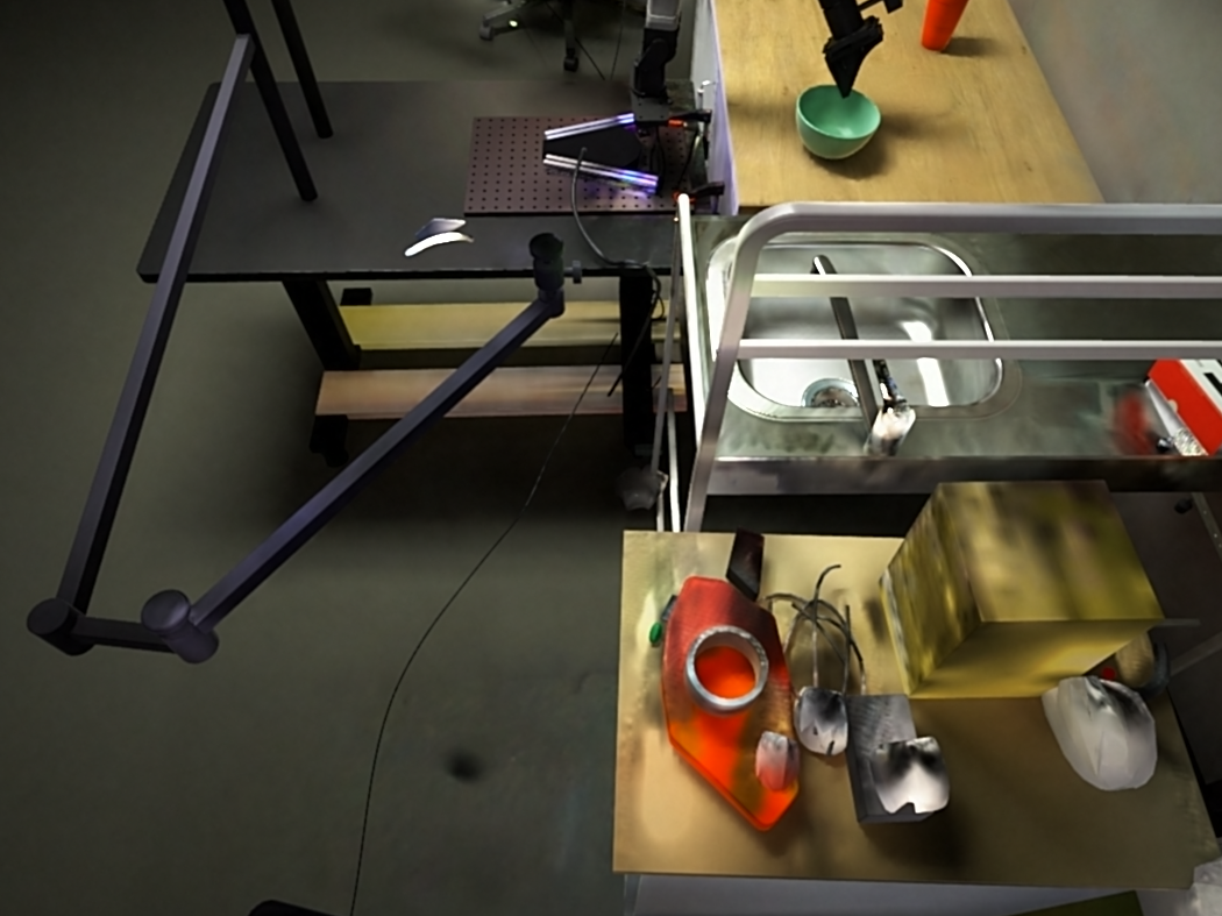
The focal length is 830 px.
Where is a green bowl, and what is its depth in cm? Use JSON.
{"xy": [839, 121], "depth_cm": 154.9}
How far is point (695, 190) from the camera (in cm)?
165.9
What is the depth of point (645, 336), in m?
2.174
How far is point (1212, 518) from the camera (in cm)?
172.0
